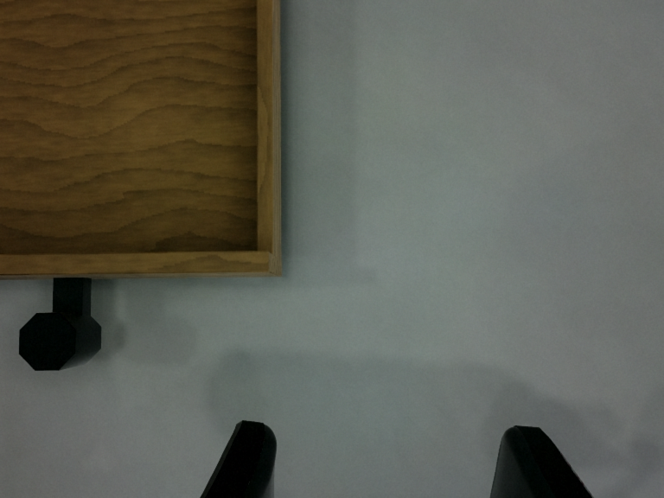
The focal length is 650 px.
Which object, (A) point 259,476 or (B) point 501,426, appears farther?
(B) point 501,426

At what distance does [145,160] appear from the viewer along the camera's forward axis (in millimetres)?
181

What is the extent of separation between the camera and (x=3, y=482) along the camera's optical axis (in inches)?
7.50

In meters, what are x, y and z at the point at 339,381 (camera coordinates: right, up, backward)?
(0.002, -0.039, -0.190)

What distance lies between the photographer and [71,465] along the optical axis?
0.624 feet

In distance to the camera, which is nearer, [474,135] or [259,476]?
[259,476]

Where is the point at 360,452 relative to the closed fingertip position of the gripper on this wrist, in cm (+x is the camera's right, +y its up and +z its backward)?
(0.1, -2.5, -8.7)

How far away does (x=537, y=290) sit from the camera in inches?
7.50

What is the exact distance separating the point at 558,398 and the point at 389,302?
0.056m

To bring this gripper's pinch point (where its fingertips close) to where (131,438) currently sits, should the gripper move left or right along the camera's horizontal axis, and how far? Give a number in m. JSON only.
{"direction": "left", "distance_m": 0.066}

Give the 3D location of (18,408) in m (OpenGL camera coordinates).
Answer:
(-0.092, -0.047, -0.192)

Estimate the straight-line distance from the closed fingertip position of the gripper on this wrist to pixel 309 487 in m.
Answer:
0.094

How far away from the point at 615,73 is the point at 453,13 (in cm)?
5.1

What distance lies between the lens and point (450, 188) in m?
0.194

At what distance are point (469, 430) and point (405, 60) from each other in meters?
0.111

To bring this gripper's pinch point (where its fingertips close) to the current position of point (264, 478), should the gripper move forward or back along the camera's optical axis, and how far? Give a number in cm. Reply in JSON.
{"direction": "back", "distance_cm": 1.7}

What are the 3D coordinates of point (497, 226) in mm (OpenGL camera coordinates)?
(49, 7, -192)

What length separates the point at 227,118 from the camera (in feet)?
0.595

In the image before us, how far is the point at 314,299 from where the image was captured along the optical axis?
0.192 m

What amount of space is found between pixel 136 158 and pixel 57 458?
0.091 metres

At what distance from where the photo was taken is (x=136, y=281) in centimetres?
19.4

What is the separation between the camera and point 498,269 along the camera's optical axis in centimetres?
19.1

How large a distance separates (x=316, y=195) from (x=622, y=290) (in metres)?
0.094
